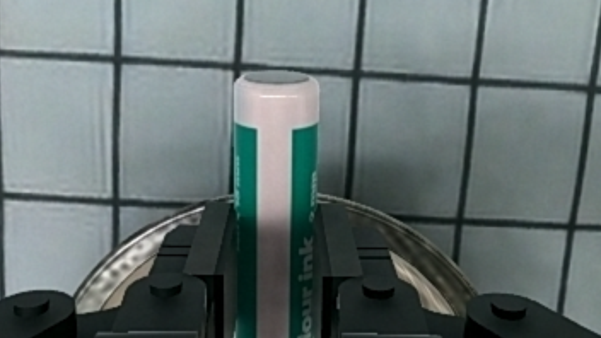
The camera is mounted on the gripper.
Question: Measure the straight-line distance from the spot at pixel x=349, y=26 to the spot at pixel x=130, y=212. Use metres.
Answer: Approx. 0.095 meters

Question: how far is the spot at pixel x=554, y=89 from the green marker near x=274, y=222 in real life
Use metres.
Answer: Approx. 0.139 meters

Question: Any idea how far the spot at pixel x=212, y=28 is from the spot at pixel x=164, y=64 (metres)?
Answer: Approx. 0.019 meters

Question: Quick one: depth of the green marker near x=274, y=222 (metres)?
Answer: Approx. 0.146 meters

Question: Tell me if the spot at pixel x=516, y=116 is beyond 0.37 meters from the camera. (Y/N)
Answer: N

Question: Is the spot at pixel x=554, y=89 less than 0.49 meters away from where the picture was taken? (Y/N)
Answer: Y

